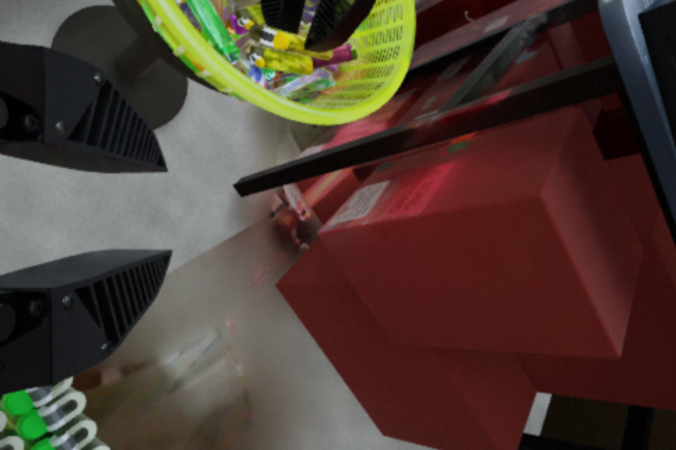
Would the yellow lighter at x=263, y=31 remain out ahead of the end effector after it moves 30 cm forward?
a. Yes
b. No
b

What's the approach-axis offset to the point at x=77, y=447 from the fingertips?
1.7 cm

How far ahead along the tool axis is the point at x=570, y=231 from the TCP?
a. 32.8 cm
b. 15.0 cm
a

How do I reposition the tool tip sideways and up or down so it's aimed at the yellow lighter at x=263, y=31?
a. right 1.5 cm, down 10.4 cm
b. right 1.5 cm, up 10.4 cm
b

Could you work out how far sideways the hand has to go to line up with the point at x=77, y=447?
a. left 3.2 cm
b. right 3.2 cm
a

How big is the sideways gap from the hand to the point at x=570, y=231, and which way?
a. left 26.5 cm
b. right 26.5 cm
b

If we only count the gripper's forward direction, how far is the point at x=523, y=182 from the fingertips?
a. 66.0 cm
b. 32.8 cm
b

The point at x=523, y=182 sideways from the fingers: how far?
a. right 22.0 cm
b. left 22.0 cm
a

